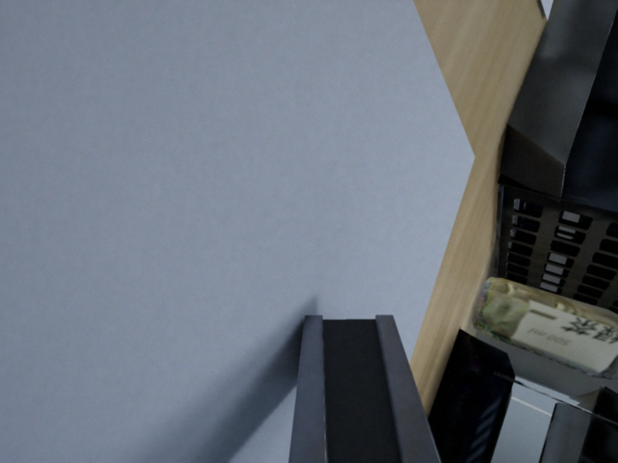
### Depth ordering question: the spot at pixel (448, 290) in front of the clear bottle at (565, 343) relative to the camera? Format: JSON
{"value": true}

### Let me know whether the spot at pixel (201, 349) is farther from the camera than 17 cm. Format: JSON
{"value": false}

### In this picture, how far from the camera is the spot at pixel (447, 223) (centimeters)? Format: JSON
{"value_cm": 24.0}

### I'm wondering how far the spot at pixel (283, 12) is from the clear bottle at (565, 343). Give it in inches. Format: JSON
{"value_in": 17.7}

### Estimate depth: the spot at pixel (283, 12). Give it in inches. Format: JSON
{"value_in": 3.1}

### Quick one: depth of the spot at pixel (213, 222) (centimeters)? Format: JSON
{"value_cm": 7.9}

